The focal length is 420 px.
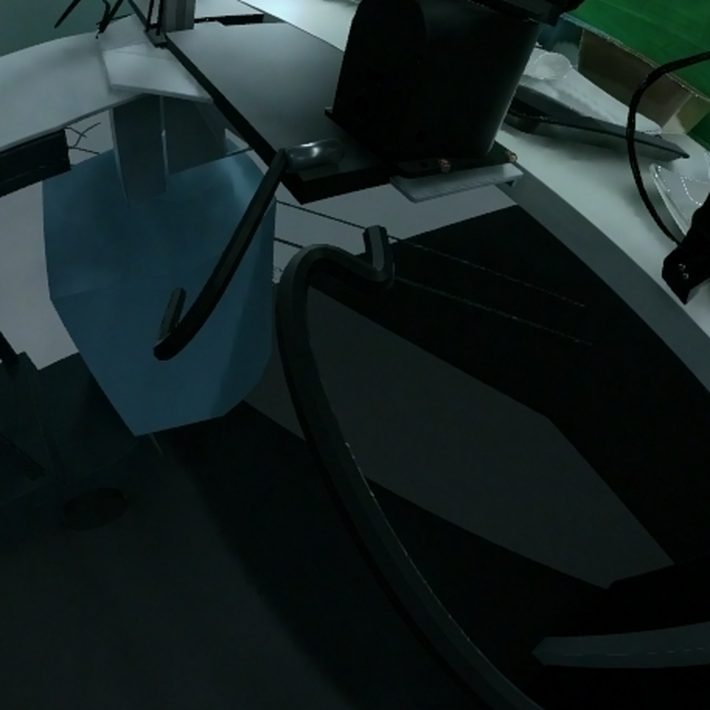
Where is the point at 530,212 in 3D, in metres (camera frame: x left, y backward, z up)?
(-0.117, -0.250, 0.095)

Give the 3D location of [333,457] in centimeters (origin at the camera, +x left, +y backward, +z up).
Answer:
(0.6, -9.9, -2.5)

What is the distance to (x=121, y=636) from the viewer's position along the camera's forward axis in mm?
596

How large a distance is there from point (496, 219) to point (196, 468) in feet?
4.475

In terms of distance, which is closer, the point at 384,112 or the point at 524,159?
the point at 384,112

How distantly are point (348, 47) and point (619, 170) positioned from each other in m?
0.262

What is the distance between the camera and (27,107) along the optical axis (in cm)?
21.5

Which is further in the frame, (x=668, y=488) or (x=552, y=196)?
(x=668, y=488)

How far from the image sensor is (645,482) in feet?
3.107

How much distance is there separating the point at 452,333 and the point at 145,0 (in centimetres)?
104.7

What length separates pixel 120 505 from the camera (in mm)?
690

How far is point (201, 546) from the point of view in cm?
73.5

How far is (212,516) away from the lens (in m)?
0.773

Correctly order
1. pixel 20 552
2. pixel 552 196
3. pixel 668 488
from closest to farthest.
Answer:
1. pixel 552 196
2. pixel 20 552
3. pixel 668 488

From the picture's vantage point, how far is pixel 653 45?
20.50 inches

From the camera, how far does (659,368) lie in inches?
47.62

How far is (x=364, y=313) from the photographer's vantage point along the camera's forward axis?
3.711 ft

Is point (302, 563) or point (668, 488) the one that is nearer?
point (302, 563)

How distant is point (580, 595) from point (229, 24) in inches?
47.62

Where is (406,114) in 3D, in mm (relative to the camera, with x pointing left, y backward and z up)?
(-21, -162, 106)

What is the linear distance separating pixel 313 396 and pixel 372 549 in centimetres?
4.1

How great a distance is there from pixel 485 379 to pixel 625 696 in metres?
0.829

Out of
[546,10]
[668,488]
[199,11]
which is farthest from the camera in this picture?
[668,488]
